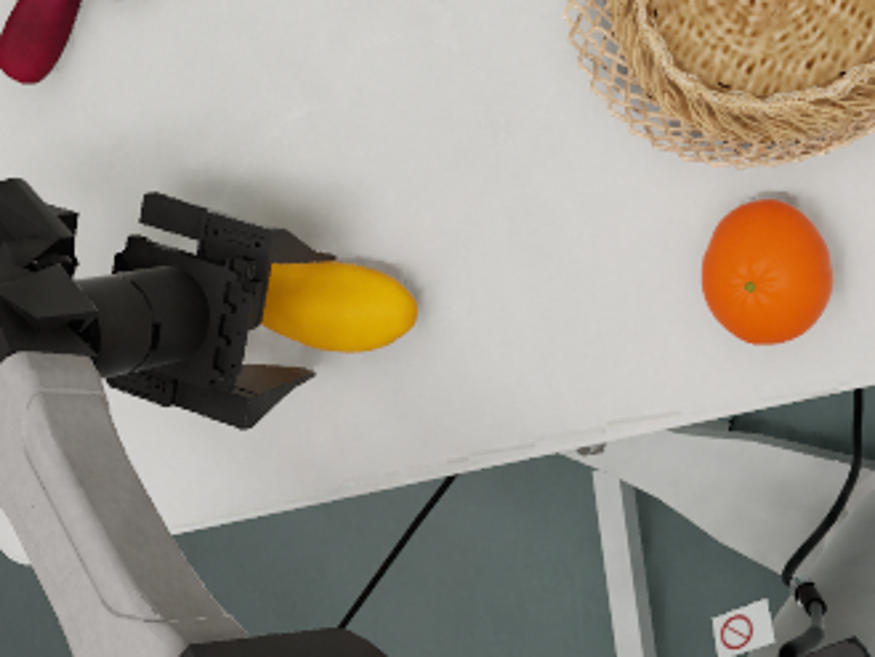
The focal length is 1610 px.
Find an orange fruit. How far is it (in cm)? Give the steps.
Pixel: (780, 275)
Edges: (768, 199), (768, 345)
Span in the image = 345 - 199 = 146 px
True span: about 8.2 cm
Distance from the camera = focal length * true span / span in the image = 1610 * 8.2 / 146 = 90.4 cm
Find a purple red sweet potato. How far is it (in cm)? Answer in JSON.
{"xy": [41, 27], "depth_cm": 112.7}
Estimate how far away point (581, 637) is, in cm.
183.7
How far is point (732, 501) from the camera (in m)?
1.628
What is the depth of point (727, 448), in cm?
162.5
